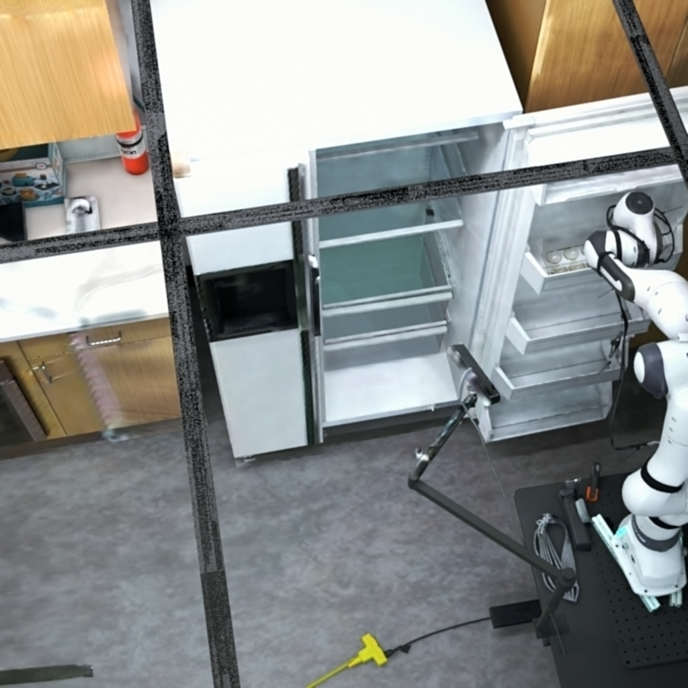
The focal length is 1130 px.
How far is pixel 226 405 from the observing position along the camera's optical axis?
3623 millimetres

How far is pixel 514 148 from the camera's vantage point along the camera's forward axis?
275.5 cm

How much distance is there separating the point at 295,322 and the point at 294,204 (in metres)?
1.953

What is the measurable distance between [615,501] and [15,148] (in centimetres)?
201.9

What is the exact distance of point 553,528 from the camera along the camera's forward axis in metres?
2.983

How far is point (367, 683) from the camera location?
12.237ft

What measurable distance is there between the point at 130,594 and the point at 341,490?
0.815 metres

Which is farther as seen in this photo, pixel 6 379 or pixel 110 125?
pixel 6 379

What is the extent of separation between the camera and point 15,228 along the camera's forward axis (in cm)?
347.2

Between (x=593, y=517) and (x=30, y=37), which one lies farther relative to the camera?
(x=593, y=517)

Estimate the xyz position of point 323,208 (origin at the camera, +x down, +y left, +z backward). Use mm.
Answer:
(-155, 23, -1296)

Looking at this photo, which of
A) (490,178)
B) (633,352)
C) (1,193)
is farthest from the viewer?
(633,352)

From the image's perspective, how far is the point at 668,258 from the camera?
2.877 m

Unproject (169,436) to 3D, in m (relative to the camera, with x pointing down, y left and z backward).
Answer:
(0.340, 0.641, -4.157)

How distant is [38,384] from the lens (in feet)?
12.048

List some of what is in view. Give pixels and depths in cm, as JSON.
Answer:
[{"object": "tied grey cable", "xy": [566, 560], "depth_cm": 293.3}, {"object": "freezer door", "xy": [250, 264], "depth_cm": 295.9}, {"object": "cupboard door", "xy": [93, 394], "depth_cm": 380.3}, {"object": "dark grey block", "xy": [582, 516], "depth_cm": 295.3}]

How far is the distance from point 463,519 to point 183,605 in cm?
157.7

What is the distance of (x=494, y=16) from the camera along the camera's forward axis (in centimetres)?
307.5
